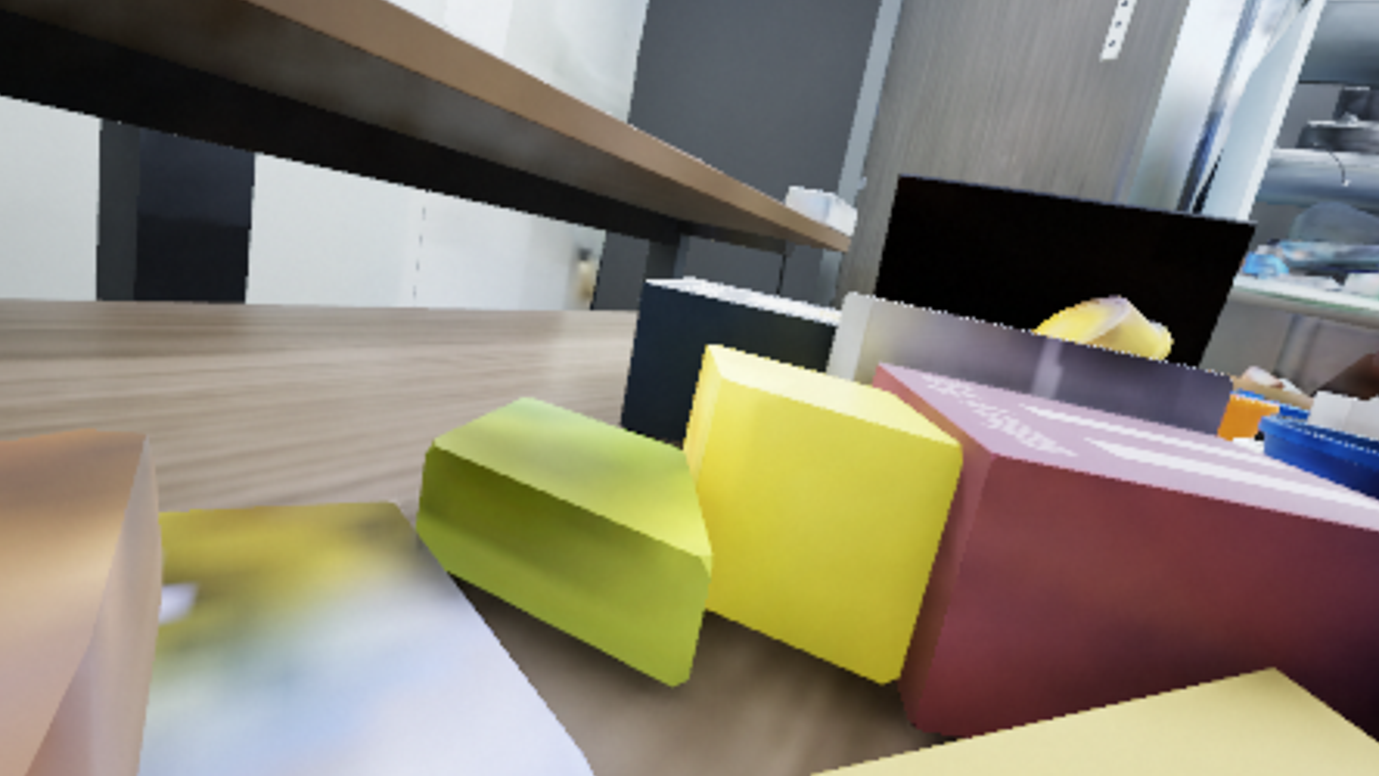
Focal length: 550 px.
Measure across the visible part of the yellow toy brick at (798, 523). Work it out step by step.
Physical size ≈ 4.5 cm
Opposite edges: (766, 633), (842, 378)
Apparent size = √((842 − 766)² + (633 − 378)²) = 266 px
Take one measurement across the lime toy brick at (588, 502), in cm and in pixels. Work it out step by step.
Physical size ≈ 3.6 cm
Opposite edges: (532, 614), (624, 431)
Apparent size = √((624 − 532)² + (614 − 431)²) = 205 px
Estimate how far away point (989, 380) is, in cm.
13.8
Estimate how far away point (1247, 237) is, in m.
0.456
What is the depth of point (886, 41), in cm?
201.2
